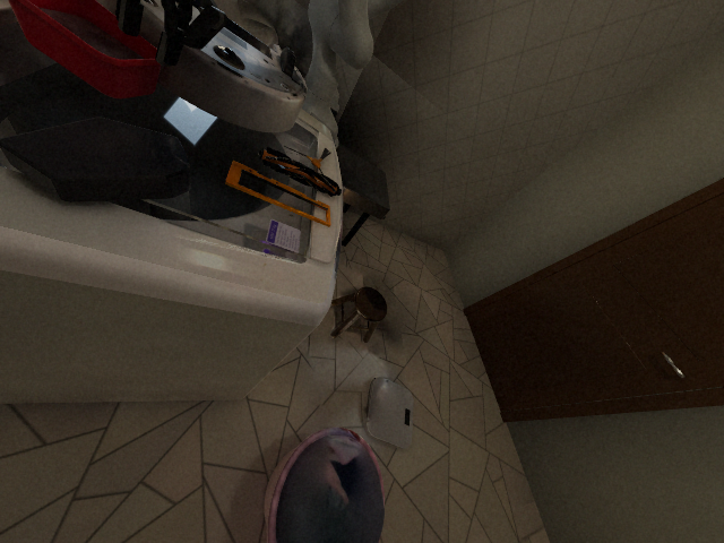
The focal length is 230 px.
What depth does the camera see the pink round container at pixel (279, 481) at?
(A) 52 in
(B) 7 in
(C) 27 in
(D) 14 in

(C)

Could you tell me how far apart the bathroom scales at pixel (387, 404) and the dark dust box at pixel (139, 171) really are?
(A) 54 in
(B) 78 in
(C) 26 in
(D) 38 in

(A)

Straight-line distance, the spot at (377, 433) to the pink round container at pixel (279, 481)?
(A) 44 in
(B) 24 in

(B)

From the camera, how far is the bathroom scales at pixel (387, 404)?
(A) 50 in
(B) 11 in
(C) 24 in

(A)

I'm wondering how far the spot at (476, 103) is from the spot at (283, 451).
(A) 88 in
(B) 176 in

(A)

